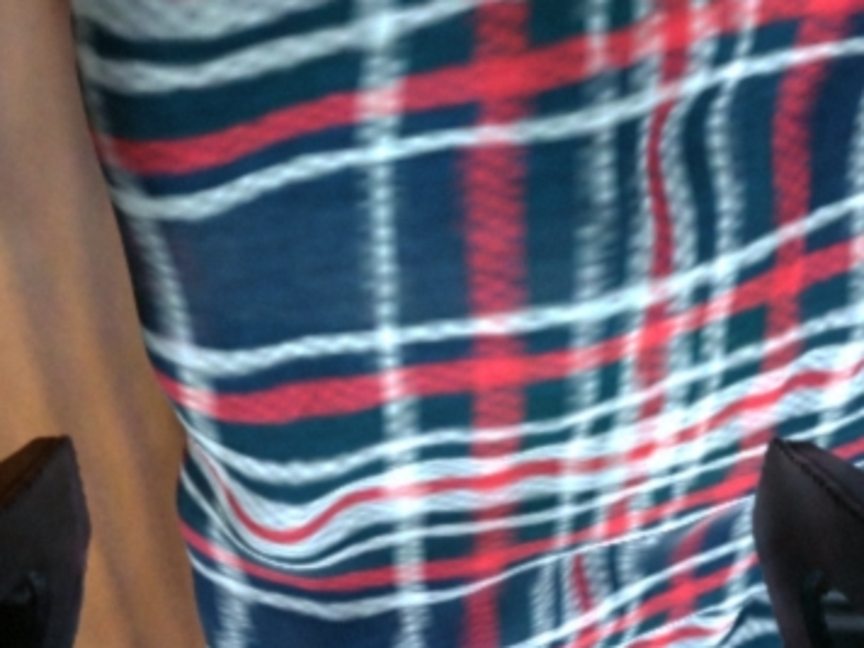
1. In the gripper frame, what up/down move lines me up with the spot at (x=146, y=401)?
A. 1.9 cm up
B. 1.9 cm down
B. 1.9 cm down
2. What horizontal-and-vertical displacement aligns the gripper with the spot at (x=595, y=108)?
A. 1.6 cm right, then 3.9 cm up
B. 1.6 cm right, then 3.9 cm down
A. 1.6 cm right, then 3.9 cm up
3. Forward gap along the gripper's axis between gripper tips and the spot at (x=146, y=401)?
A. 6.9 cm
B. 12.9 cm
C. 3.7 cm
C. 3.7 cm
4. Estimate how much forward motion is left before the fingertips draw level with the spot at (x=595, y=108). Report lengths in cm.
1.0 cm
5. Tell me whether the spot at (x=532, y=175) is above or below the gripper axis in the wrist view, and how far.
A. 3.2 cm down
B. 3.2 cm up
B. 3.2 cm up
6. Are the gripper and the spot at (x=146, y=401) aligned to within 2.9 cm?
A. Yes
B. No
B. No
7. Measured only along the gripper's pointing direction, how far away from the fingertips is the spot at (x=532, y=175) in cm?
1.0 cm
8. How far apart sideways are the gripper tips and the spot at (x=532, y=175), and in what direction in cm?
1.1 cm right
